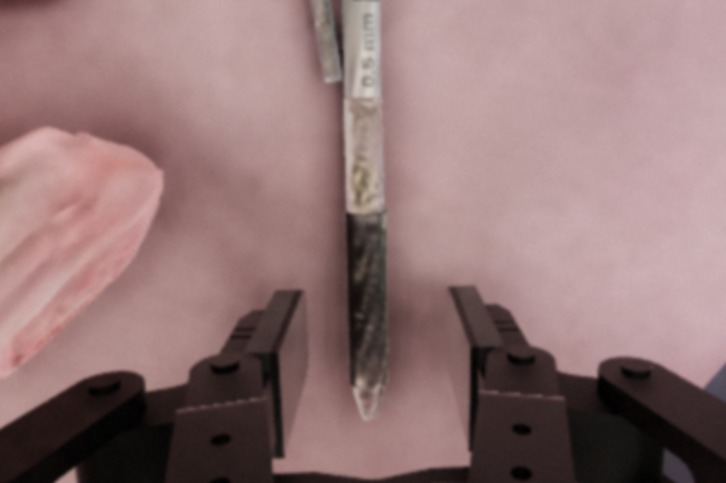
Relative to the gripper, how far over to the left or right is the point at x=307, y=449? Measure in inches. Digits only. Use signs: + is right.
-0.8
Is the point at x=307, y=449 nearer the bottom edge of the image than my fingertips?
yes
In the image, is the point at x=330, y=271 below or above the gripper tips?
above
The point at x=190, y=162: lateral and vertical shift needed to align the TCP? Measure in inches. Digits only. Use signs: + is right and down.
[-1.8, -1.6]
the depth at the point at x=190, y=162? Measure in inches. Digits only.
6.1
